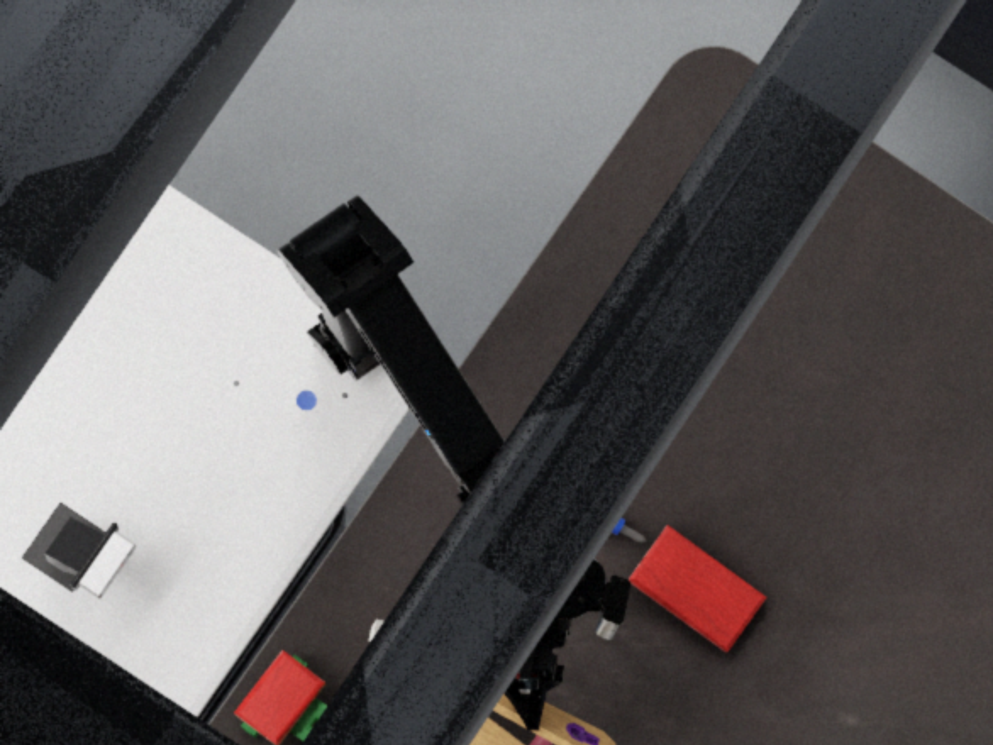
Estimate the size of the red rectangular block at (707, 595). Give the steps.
Actual size ≈ 11.7 cm
Edge pixels: (647, 552), (747, 625)
Size in pixels = √((747 − 647)² + (625 − 552)²) = 124 px
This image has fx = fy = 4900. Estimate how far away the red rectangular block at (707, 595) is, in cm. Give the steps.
Depth = focal length × actual size / size in pixels = 4900 × 11.7 / 124 = 462.3 cm
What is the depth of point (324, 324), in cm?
450.3
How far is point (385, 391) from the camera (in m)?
4.651
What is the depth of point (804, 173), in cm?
245.4
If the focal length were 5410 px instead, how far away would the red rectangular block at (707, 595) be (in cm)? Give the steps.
Depth = focal length × actual size / size in pixels = 5410 × 11.7 / 124 = 510.5 cm
